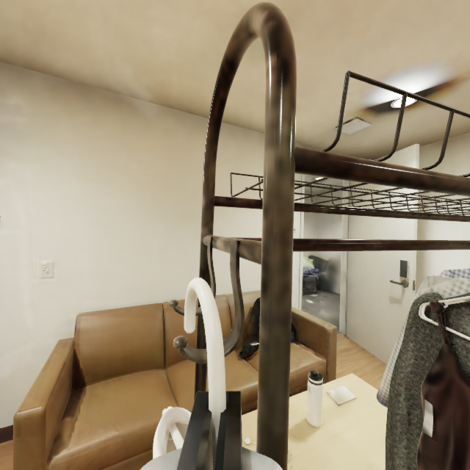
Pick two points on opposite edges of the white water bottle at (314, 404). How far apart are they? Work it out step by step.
True size ≈ 27.4 cm
Endpoints: (314, 425), (316, 370)
Size in pixels = √((316 − 314)² + (425 − 370)²) = 55 px
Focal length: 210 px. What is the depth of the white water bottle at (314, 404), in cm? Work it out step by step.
Distance = focal length × true size / size in pixels = 210 × 27.4 / 55 = 104.6 cm
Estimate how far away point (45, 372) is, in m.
1.128
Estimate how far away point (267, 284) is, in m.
0.126
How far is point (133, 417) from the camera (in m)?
1.142
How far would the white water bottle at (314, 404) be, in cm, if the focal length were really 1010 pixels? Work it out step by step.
Distance = focal length × true size / size in pixels = 1010 × 27.4 / 55 = 503.2 cm
